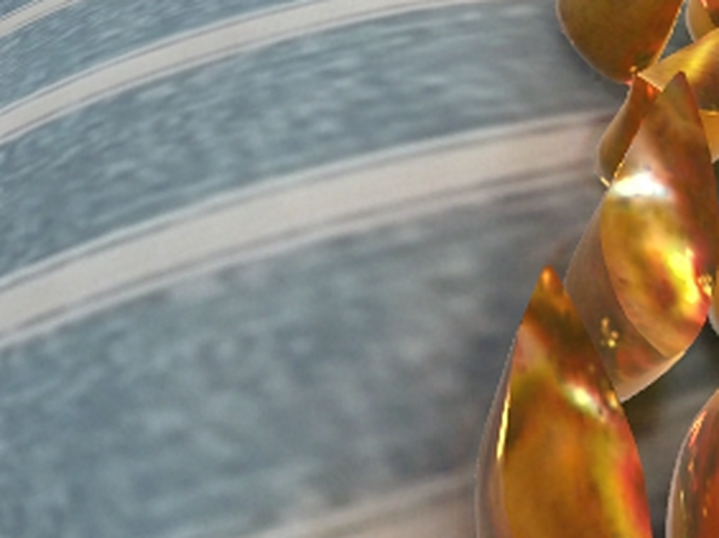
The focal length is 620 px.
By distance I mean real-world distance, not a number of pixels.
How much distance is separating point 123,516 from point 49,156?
0.349 ft

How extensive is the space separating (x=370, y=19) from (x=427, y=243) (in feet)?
0.277

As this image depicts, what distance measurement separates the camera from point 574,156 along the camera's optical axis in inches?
5.37

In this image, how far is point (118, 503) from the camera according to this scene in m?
0.104

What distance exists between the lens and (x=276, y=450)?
0.106 metres

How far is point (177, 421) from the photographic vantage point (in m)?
0.112

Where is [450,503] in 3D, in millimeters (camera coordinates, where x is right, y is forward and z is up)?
(15, 97, -39)

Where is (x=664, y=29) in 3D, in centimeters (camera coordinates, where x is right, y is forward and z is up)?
(7.0, 13.0, 6.1)

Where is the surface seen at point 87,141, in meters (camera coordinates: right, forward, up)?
(-0.075, 0.161, 0.038)

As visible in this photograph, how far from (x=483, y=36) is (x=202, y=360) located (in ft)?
0.375

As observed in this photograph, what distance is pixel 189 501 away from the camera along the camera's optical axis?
103mm

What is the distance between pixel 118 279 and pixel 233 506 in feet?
0.194

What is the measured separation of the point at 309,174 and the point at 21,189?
0.272 ft

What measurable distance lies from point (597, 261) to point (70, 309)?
0.109 m

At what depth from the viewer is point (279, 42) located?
0.173m

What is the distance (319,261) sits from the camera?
5.02 inches

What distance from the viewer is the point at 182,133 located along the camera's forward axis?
156mm

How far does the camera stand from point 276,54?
0.170m
